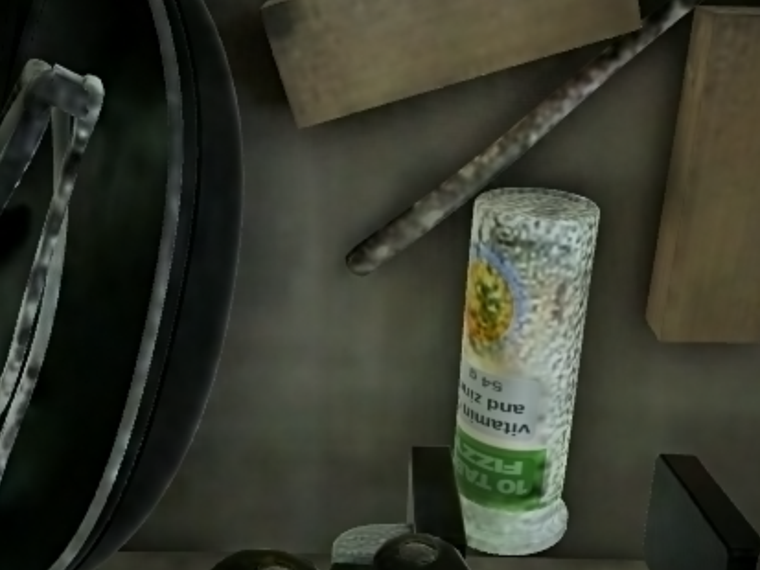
The small white cylinder at column 514, row 377 is roughly 2.8 cm across.
Physically, the small white cylinder at column 514, row 377 is about 7.9 cm in length.
Of the pair the block at column 724, row 105 and the glasses at column 81, row 96, the one farther out is the block.
The small white cylinder at column 514, row 377 sits 21.9 cm from the camera.
